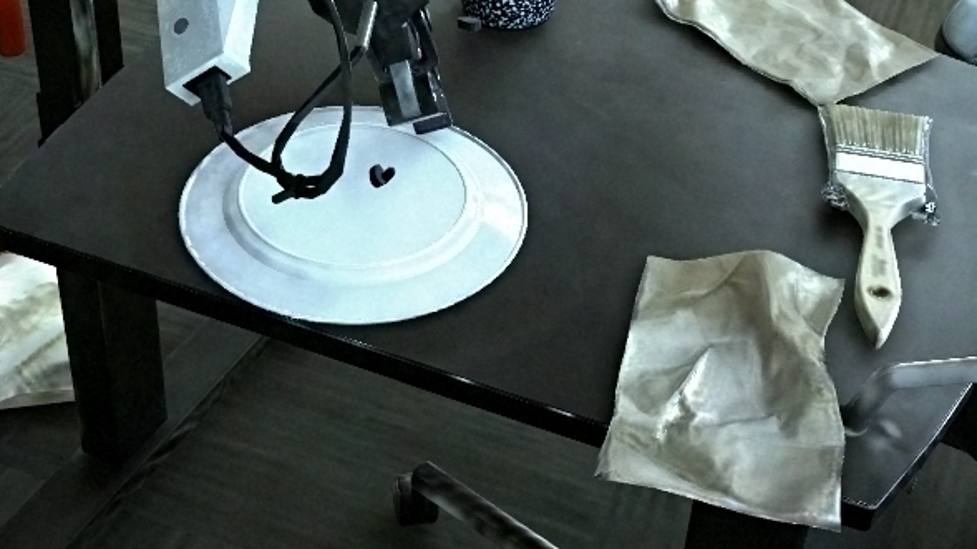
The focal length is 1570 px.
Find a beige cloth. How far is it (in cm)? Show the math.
Location: (712, 395)
Edges: (625, 351), (837, 401)
Size in the image = √((837 - 625)² + (401 - 351)²) = 218 px
True size ≈ 10.0 cm
Depth = focal length × true size / size in the image = 1570 × 10.0 / 218 = 72.0 cm
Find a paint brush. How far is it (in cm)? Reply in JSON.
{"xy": [868, 148], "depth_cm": 88.7}
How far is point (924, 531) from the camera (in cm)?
158.0
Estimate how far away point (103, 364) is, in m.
1.469
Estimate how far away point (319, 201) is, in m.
0.851
